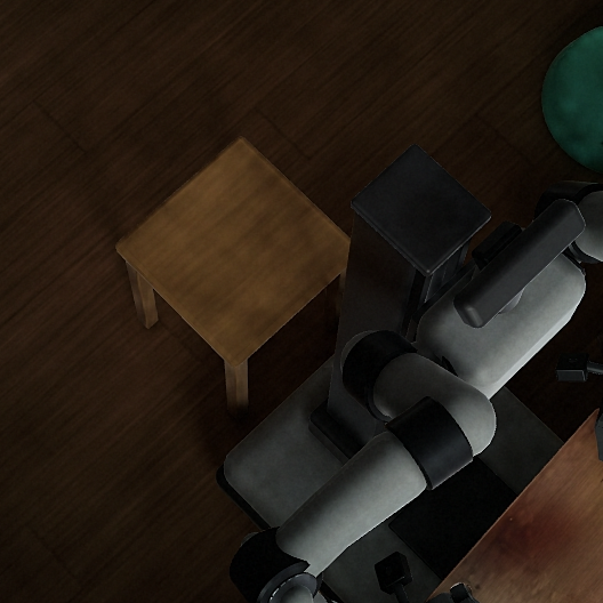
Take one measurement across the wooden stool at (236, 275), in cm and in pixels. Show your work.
Actual size ≈ 29.9 cm
Opposite edges: (187, 322), (314, 204)
Apparent size = √((314 - 187)² + (322 - 204)²) = 173 px
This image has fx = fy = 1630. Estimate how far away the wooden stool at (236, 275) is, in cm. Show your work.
Distance from the camera = focal length × actual size / apparent size = 1630 × 29.9 / 173 = 281.7 cm
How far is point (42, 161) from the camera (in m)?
3.252
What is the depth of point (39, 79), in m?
3.318
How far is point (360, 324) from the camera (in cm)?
224.2
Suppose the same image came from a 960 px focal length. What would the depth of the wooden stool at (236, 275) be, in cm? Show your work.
Distance from the camera = focal length × actual size / apparent size = 960 × 29.9 / 173 = 165.9 cm
